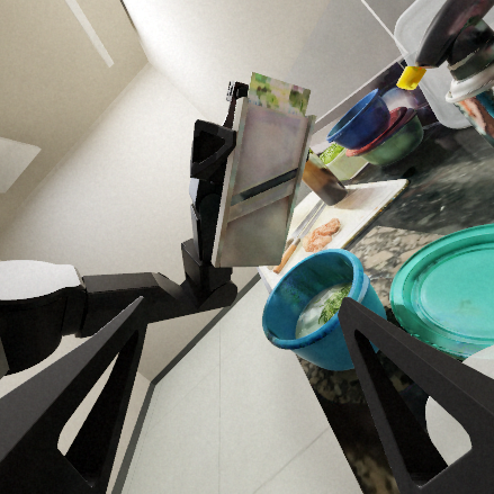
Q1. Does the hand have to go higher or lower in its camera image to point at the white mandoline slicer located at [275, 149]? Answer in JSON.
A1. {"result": "up"}

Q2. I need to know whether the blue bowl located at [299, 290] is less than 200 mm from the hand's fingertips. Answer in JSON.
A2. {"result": false}

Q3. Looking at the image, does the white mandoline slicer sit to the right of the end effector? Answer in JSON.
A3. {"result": true}

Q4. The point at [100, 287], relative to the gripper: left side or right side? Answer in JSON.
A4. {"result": "left"}

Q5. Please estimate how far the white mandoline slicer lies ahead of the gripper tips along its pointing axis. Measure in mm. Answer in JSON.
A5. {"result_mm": 160}

